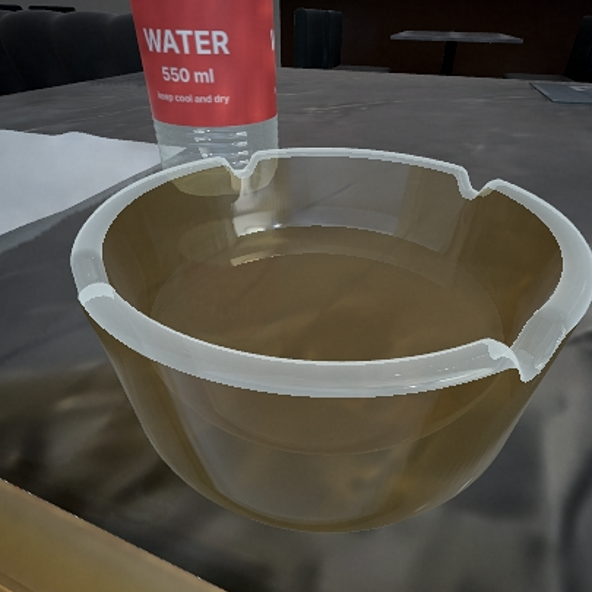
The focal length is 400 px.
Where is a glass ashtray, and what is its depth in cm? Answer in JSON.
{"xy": [262, 370], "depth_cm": 4.9}
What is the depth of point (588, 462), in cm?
8.5
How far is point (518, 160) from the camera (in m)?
0.271
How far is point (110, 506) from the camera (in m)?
0.076
